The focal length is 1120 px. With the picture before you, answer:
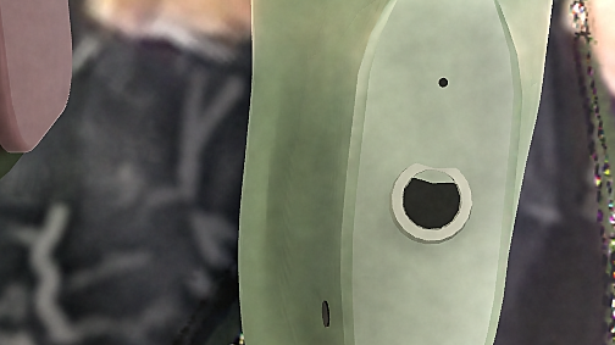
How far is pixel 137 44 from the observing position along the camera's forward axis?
0.284 meters

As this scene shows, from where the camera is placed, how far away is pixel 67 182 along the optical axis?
279 millimetres

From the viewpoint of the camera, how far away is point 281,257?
0.758ft

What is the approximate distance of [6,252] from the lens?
276 millimetres

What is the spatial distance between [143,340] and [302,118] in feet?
0.271

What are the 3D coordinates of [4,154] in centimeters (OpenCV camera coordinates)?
(-3.5, -0.2, 13.2)

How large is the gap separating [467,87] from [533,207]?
0.108 m

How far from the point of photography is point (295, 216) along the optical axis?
22.3 centimetres

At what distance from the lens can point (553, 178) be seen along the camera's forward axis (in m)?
0.286

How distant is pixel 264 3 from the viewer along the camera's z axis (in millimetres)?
251

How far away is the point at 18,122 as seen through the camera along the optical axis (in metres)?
0.129

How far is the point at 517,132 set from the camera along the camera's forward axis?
18.7 centimetres

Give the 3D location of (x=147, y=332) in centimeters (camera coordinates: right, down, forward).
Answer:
(-3.9, 3.9, 27.5)

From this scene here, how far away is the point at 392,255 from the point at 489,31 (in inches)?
1.60

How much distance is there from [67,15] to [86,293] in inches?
5.30

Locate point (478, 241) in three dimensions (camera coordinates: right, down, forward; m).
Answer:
(0.029, 0.012, 0.187)

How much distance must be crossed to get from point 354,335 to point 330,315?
15 millimetres
